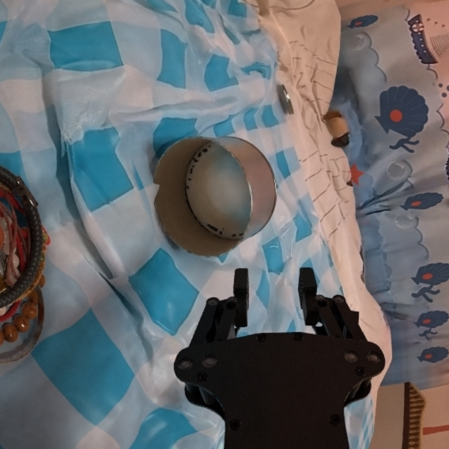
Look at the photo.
Q1. Compute the depth of the metal tin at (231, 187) in camera coordinates. Give it in inches.
A1. 10.3 in

Q2. Compute the depth of the point at (107, 40) in camera coordinates. Give it in inches.
A2. 7.1 in

Q3. Compute the depth of the point at (198, 30) in camera coordinates. Give it in inches.
A3. 12.0 in

Q4. Compute the depth of the point at (67, 54) in camera coordinates. Give it in inches.
A4. 6.1 in

